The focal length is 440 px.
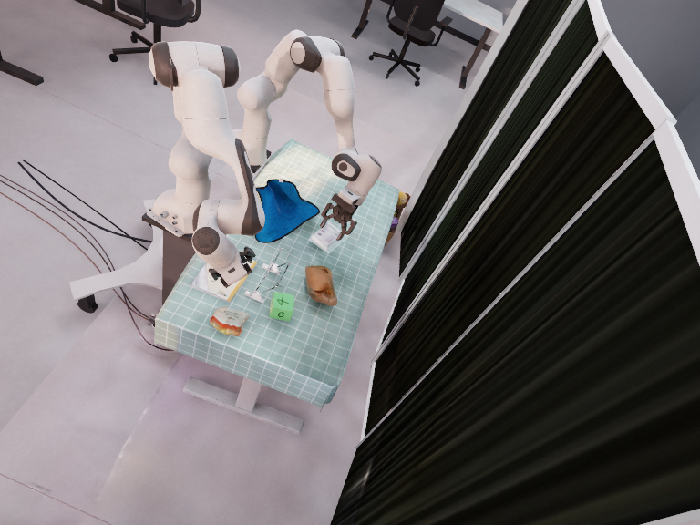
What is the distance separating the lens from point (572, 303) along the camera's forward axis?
31.52 inches

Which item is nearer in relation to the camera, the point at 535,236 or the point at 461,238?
the point at 535,236

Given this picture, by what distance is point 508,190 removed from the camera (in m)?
1.411

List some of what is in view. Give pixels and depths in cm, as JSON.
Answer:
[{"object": "white rectangular box", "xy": [329, 241], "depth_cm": 170.5}, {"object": "crumpled container", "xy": [231, 318], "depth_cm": 143.8}, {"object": "blue cloth", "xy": [283, 212], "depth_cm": 184.4}]

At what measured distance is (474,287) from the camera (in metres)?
1.414

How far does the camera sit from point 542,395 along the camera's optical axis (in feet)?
2.454

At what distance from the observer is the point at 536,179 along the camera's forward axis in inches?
49.12

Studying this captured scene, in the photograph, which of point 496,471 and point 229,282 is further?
point 229,282

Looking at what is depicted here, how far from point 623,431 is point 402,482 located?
0.822 m

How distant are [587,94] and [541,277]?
20.74 inches

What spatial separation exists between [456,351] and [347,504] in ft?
2.730

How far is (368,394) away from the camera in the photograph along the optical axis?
2.201 meters

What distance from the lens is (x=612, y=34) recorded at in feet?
3.658

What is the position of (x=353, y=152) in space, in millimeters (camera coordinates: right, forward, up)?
(12, 1666, 416)

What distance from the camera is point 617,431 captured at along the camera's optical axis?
54.2 centimetres

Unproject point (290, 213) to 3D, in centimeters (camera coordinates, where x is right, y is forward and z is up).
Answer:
(-25.0, 185.6, 20.4)

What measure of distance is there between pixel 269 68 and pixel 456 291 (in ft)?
3.518

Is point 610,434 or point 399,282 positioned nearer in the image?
point 610,434
